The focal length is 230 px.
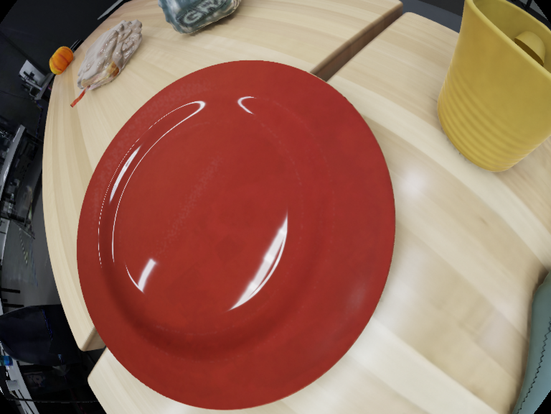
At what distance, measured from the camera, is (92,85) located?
29.9cm

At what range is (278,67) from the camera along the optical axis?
148mm

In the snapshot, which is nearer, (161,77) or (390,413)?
(390,413)

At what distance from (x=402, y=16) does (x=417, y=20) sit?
0.019 metres

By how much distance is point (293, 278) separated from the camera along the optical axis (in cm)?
11.9

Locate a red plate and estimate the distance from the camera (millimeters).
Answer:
(233, 255), 135 millimeters

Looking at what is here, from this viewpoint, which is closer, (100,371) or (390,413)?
(390,413)

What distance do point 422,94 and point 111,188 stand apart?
282mm

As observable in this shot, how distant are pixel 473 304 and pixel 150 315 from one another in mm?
219

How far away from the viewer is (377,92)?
0.152 m

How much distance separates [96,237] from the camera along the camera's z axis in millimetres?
159

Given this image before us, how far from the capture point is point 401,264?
0.116m

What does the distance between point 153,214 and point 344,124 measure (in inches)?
5.96

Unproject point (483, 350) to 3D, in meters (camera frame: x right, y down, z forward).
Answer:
(0.133, 0.092, 0.081)

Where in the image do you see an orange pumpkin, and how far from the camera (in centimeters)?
(67, 57), 56.0 centimeters

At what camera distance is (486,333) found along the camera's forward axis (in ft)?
0.276

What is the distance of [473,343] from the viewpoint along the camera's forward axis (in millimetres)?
85

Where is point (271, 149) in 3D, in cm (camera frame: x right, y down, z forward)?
(-0.3, -3.8, 14.9)

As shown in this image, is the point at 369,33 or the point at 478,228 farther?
the point at 369,33
